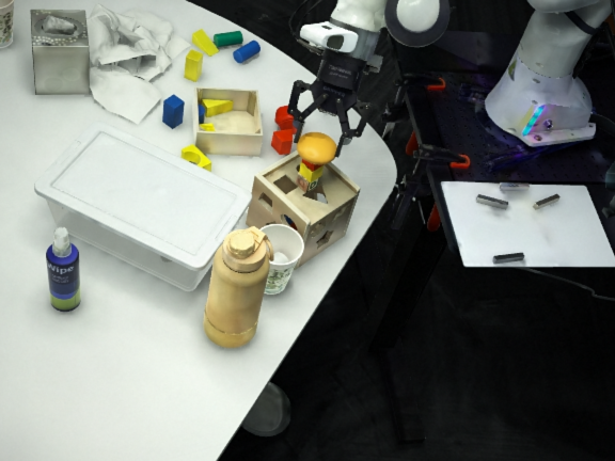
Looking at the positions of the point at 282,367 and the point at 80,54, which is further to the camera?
the point at 282,367

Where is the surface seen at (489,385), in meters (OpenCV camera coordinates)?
(0.492, 0.420, 2.439)

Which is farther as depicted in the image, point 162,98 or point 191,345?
point 162,98

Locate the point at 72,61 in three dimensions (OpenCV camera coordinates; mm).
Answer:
(-466, -335, 1803)

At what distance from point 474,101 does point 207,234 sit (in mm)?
645

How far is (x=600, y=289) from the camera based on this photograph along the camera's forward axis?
272.2 centimetres

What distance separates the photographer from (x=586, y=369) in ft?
8.296

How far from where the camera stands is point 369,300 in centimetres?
246.4

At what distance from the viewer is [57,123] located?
1817 mm

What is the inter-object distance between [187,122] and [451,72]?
0.563 m

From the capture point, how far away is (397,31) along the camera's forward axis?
140.3 cm

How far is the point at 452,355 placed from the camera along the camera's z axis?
8.131 feet

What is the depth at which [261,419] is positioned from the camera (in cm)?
225.7

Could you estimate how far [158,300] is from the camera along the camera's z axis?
1.600 m

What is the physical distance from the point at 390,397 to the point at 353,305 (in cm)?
32.5

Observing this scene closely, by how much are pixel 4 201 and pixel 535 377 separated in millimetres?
1503

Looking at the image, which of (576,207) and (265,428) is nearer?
(576,207)
